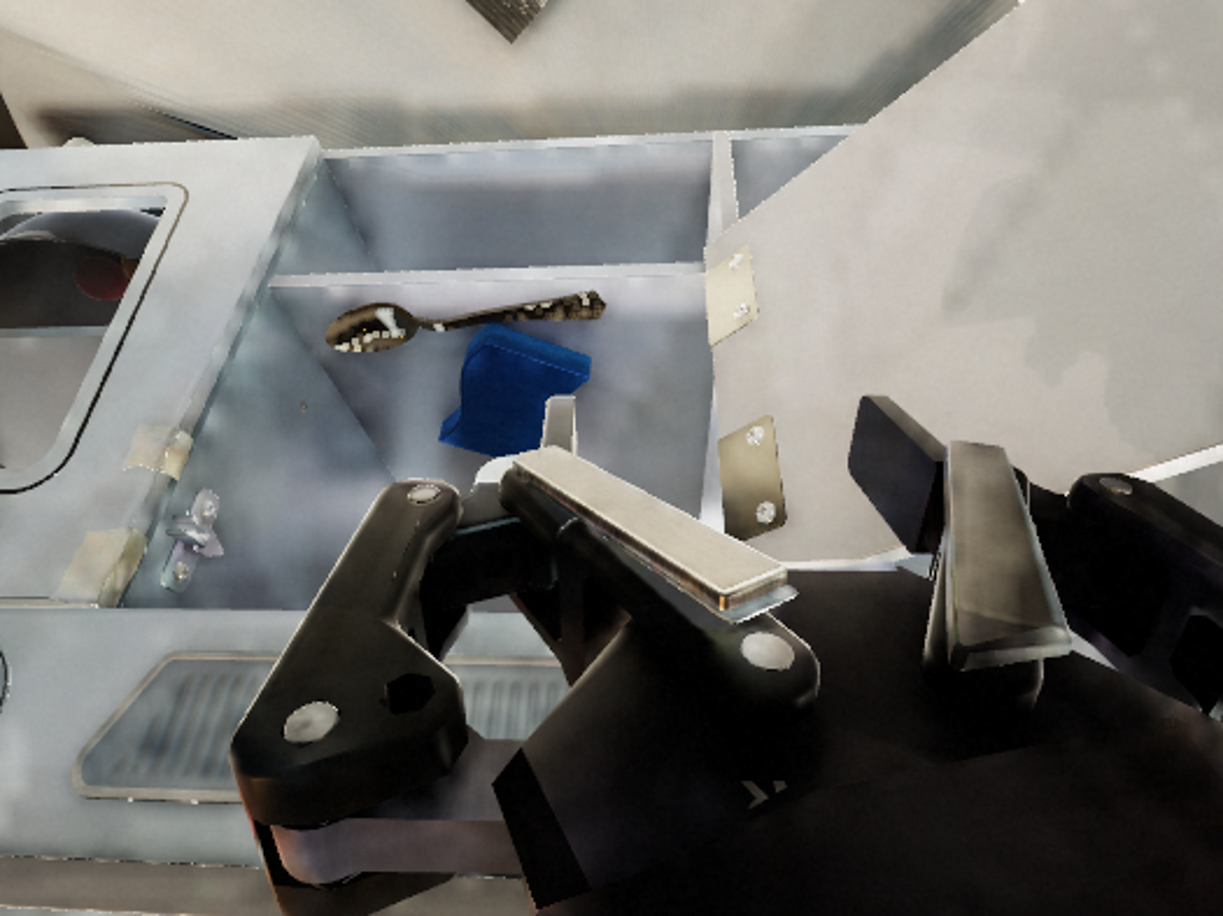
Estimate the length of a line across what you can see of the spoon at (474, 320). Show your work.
Actual size ≈ 14.8 cm
Opposite edges: (328, 330), (603, 313)
Size in pixels = √((603 - 328)² + (330 - 313)²) = 276 px
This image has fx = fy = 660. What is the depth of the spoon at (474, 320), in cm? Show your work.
Depth = focal length · actual size / size in pixels = 660 · 14.8 / 276 = 35.4 cm
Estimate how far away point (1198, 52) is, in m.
0.180
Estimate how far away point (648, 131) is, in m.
0.466
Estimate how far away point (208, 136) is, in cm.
48.1
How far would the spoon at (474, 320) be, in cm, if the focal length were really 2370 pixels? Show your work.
Depth = focal length · actual size / size in pixels = 2370 · 14.8 / 276 = 127.1 cm
